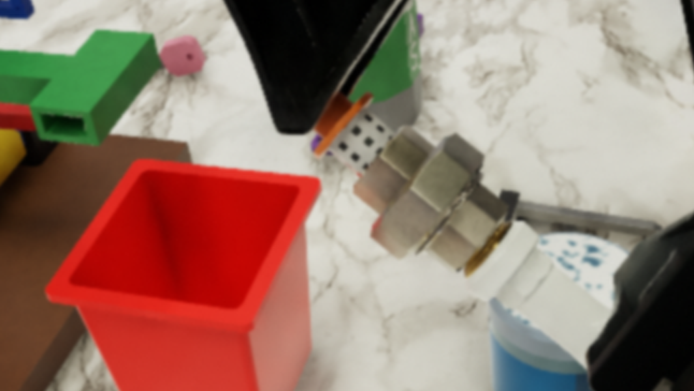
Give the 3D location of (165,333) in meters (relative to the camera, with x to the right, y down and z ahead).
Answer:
(-0.073, 0.055, 0.450)

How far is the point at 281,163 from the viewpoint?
65.1cm

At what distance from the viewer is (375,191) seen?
351 mm

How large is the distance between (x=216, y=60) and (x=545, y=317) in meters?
0.440

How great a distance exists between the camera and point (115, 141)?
651 mm

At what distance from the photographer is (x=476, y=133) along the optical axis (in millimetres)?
653

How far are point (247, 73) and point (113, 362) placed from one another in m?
0.297

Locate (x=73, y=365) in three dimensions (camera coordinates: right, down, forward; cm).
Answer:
(-13.2, 8.3, 54.2)

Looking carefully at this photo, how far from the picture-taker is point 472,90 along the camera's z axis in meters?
0.687

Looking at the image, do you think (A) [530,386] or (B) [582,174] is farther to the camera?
(B) [582,174]

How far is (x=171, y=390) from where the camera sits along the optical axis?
1.567 ft

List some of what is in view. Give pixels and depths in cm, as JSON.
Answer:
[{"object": "red bin", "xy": [161, 317], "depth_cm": 43.2}, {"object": "silver threaded pipe fitting", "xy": [446, 193], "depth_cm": 34.1}]

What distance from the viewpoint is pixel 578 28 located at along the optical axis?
727 millimetres

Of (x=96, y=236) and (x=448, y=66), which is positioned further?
(x=448, y=66)

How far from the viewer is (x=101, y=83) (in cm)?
41.2

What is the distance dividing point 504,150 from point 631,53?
0.121 m

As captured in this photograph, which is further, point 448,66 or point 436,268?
point 448,66
